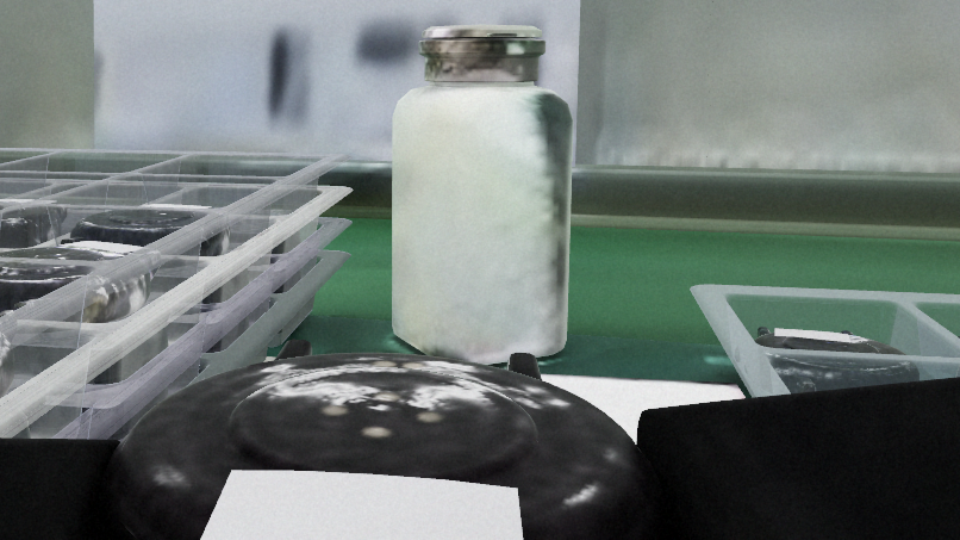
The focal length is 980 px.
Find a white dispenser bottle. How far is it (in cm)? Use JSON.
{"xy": [497, 192], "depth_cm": 29.5}
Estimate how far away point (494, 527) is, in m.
0.063
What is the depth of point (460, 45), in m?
0.295
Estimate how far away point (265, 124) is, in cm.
62.3
